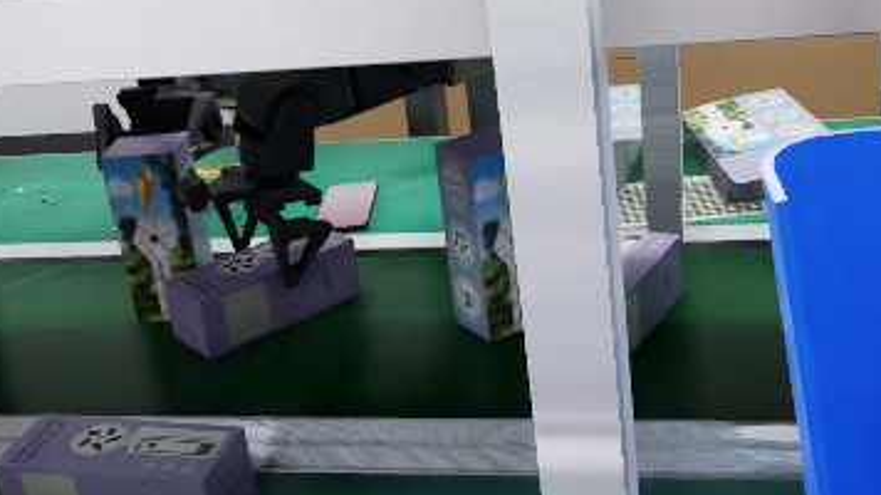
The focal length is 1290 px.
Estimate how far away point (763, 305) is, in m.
1.280
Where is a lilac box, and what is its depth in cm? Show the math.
Position in the image: (221, 322)
Edges: (170, 326), (355, 253)
Size in the image = √((355 - 170)² + (326 - 253)²) = 199 px
Physical size ≈ 21.0 cm
Depth = focal length × physical size / size in the image = 1290 × 21.0 / 199 = 136.1 cm
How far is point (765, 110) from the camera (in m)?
1.610
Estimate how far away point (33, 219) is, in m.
1.738
